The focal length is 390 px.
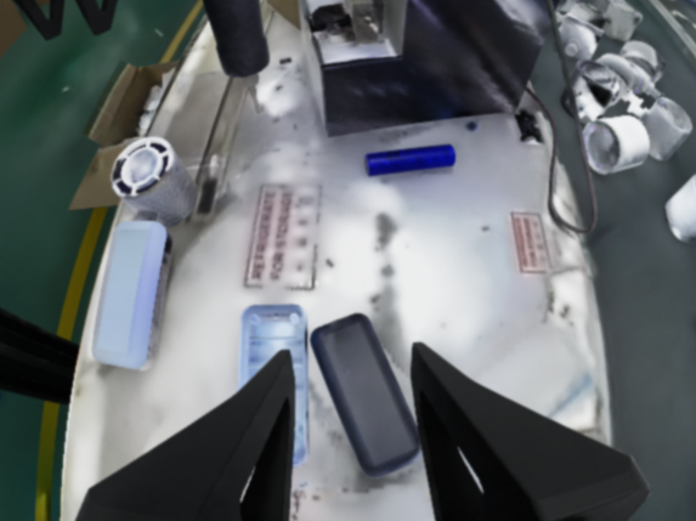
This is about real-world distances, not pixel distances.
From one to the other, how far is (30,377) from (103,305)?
1.145 feet

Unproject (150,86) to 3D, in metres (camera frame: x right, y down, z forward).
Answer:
(-0.650, -0.565, 1.089)

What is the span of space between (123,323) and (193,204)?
0.111 m

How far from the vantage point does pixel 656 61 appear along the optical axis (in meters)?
0.353

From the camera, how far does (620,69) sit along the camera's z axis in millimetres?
332

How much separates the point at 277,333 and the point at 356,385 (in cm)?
6.3

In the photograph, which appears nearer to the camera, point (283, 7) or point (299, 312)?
point (299, 312)

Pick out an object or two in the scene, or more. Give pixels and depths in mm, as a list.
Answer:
- light blue cover [135,239]: 244 mm
- dark grey box [417,51]: 254 mm
- dark grey case [368,426]: 217 mm

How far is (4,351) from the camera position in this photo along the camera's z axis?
345 millimetres

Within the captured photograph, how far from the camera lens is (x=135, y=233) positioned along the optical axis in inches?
9.66

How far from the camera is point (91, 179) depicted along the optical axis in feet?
2.649

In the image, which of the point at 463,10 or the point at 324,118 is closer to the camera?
the point at 463,10

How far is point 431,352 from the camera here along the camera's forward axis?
0.331ft

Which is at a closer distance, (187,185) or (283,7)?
(187,185)

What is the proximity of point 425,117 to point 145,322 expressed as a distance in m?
0.274

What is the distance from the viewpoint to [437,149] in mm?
294

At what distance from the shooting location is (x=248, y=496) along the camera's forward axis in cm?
8.6

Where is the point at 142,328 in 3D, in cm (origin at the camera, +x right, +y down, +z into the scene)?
(-13.2, 4.4, 22.7)
